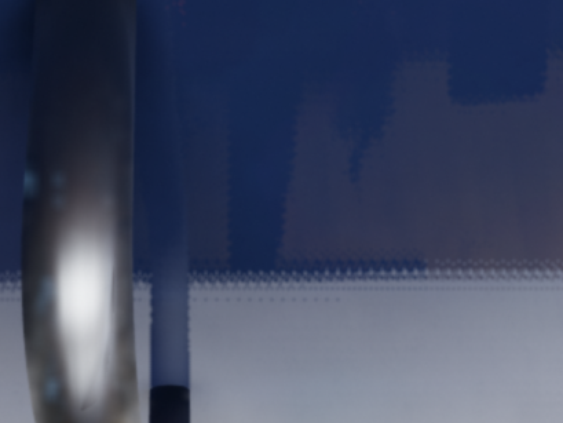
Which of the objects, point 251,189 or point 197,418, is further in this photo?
point 197,418

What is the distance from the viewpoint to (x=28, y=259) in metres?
0.06

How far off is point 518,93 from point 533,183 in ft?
0.06

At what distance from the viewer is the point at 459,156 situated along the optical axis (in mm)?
88

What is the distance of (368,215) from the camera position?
9.8cm

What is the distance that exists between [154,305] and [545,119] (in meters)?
0.06

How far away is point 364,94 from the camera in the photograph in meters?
0.08

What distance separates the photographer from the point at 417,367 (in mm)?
149

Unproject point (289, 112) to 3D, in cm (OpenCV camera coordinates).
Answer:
(0.1, -0.8, 8.0)

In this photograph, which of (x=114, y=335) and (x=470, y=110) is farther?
(x=470, y=110)

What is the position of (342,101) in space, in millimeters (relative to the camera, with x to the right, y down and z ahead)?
(5, -9, 79)

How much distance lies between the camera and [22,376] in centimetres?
14.6

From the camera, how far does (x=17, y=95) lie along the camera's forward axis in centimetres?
7.5

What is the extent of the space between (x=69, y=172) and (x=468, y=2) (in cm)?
3.0

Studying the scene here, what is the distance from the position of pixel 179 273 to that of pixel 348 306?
0.079ft

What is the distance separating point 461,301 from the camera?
0.12 meters

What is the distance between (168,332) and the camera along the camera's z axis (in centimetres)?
12.9

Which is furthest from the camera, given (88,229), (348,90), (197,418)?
(197,418)

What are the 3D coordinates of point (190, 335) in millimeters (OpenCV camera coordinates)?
(-12, 17, 131)

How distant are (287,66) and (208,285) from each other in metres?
0.05

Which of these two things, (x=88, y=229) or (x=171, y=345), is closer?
(x=88, y=229)

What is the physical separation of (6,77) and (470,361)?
95 mm

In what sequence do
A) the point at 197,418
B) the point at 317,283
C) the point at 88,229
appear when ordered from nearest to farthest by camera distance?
the point at 88,229 < the point at 317,283 < the point at 197,418
